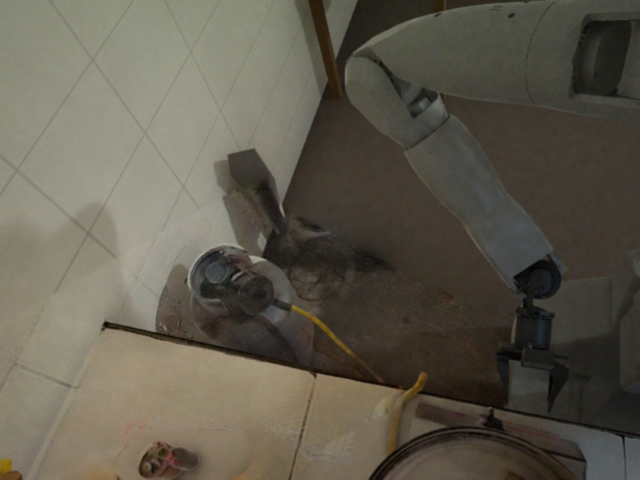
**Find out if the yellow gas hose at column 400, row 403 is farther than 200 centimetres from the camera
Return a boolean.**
False

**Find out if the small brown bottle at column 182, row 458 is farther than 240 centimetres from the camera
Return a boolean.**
False

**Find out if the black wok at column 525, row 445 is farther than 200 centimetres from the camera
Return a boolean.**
False

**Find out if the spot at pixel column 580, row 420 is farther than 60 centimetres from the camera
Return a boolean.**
True

